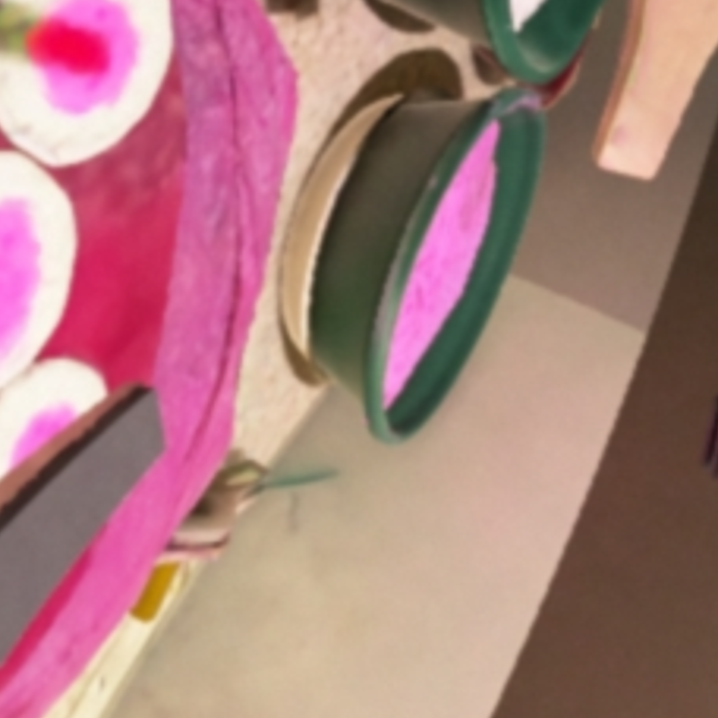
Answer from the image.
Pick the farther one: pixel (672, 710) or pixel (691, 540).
Pixel (691, 540) is farther.
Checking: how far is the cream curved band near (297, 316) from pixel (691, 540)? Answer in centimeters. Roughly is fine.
It's about 50 cm.
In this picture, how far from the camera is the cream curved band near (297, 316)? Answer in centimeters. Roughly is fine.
Maybe 55 cm.
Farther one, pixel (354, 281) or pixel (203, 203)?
That would be pixel (354, 281).
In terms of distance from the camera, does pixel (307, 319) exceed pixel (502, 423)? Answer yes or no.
no
